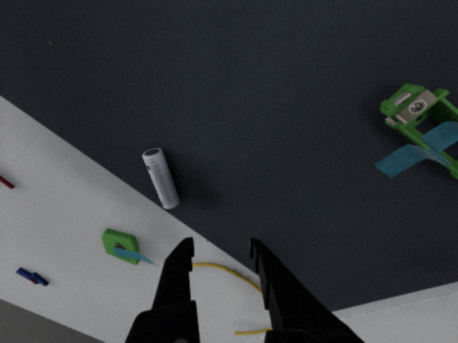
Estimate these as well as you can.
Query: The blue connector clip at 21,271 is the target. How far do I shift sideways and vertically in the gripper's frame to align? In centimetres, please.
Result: The gripper should go 34.0 cm left and 17.0 cm down.
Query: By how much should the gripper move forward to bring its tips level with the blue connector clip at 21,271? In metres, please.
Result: Estimated 0.149 m.
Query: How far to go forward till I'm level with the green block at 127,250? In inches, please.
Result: Still 3.0 in.
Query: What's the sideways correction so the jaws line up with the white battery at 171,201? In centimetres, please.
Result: Best guess: 4.3 cm left.
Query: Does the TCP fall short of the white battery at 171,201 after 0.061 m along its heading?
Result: No
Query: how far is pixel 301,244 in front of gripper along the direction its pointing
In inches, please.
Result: Estimated 1.6 in.
